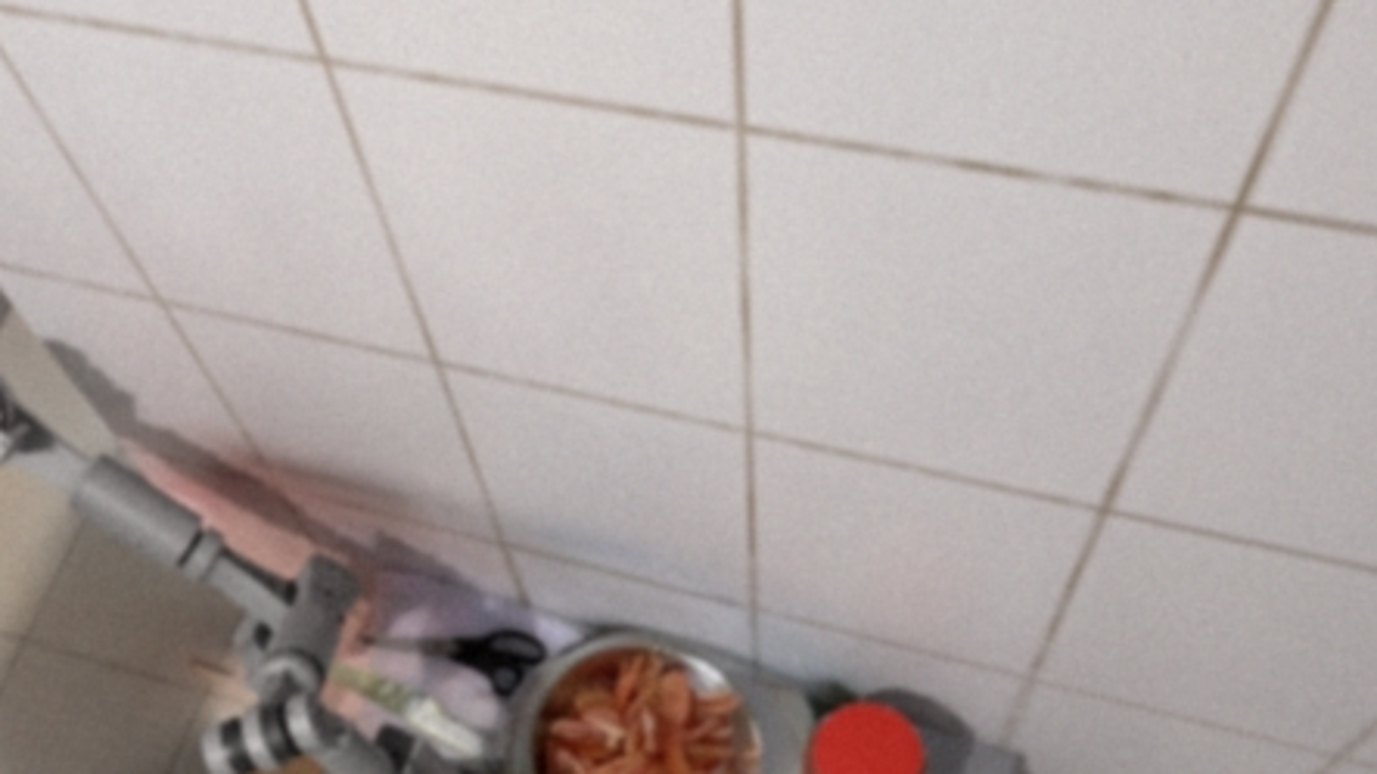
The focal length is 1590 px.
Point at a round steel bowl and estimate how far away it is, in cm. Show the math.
Pixel: (514, 763)
Edge pixels: (497, 760), (761, 760)
Size in the image = 761 − 497 = 264 px
Actual size ≈ 26.4 cm
Depth = focal length × actual size / size in the image = 1590 × 26.4 / 264 = 159.0 cm
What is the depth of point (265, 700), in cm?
124.8
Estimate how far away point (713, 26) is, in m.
0.80
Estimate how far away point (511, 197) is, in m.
1.01
